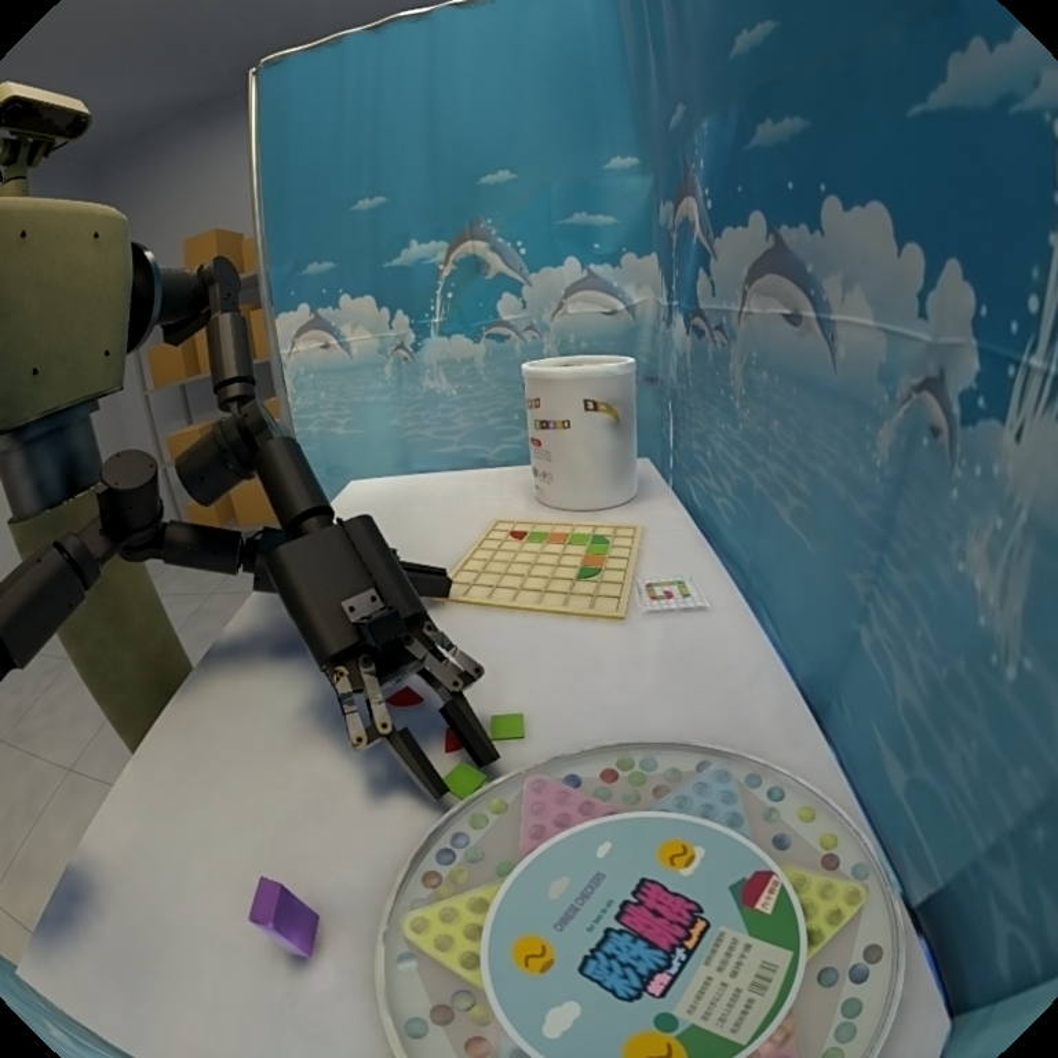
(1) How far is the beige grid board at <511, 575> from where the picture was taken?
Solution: It's 58.2 cm away.
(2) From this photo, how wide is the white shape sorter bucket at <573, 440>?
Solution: Somewhere near 16.5 cm.
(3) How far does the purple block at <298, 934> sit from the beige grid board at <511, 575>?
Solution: My estimate is 44.7 cm.
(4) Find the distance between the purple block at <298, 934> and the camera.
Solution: Roughly 18.4 cm.
